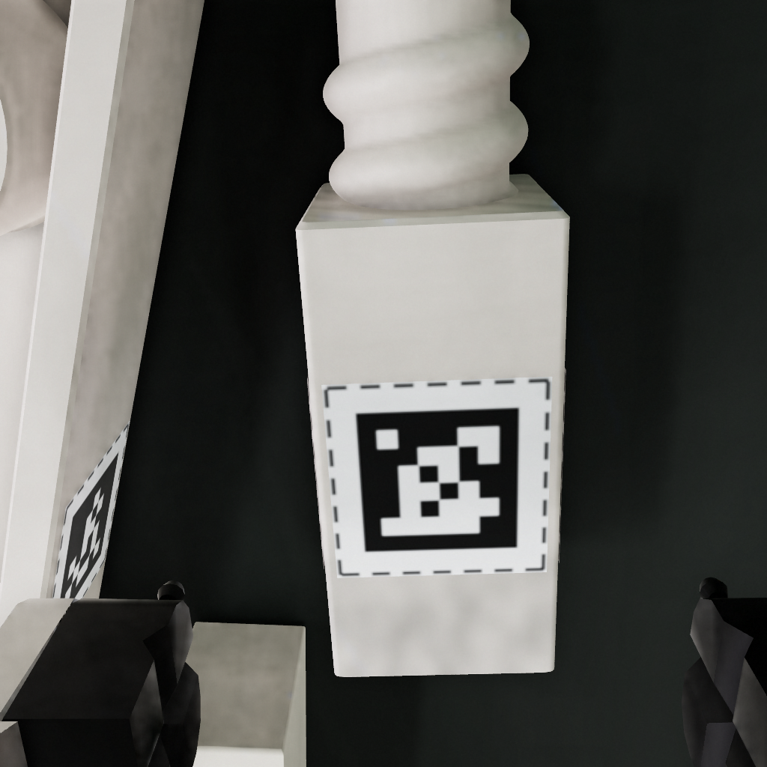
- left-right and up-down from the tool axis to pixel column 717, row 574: 5.0 cm right, 2.9 cm down.
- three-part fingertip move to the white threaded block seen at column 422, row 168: 0.2 cm left, 4.2 cm up, 2.8 cm forward.
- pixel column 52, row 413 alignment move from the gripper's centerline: 4.5 cm left, 1.4 cm up.
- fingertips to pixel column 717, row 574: 8.1 cm.
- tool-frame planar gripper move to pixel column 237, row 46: 2.6 cm left, 5.5 cm up.
